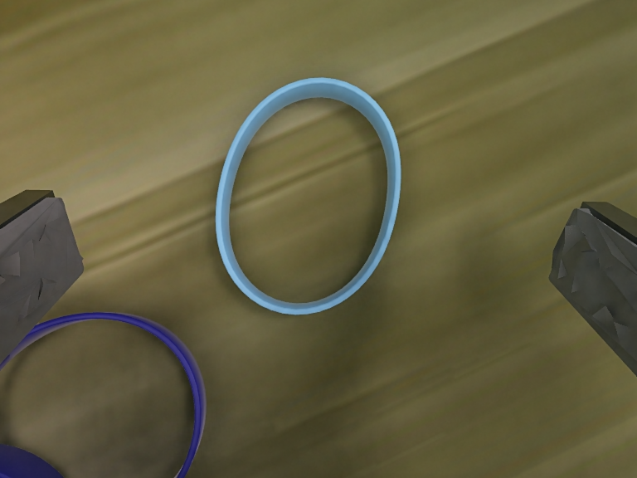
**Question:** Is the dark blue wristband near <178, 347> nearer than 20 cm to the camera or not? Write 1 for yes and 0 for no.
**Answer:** 1

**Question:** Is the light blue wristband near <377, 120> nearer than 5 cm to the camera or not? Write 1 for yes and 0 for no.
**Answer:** 0

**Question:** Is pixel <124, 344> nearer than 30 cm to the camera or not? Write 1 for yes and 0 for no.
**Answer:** 1

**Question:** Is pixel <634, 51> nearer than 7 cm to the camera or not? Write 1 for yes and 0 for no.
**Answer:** 0

